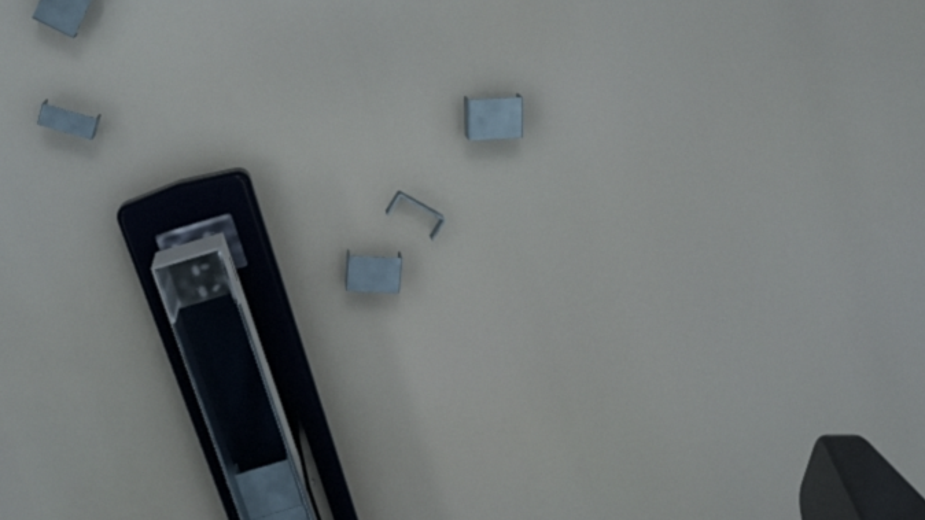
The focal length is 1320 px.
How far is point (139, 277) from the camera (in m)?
0.306
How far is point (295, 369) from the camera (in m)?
0.313
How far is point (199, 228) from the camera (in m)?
0.302
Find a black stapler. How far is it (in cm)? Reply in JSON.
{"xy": [277, 402], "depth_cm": 29.5}
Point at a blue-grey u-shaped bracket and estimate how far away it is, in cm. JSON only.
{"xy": [500, 114], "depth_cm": 30.3}
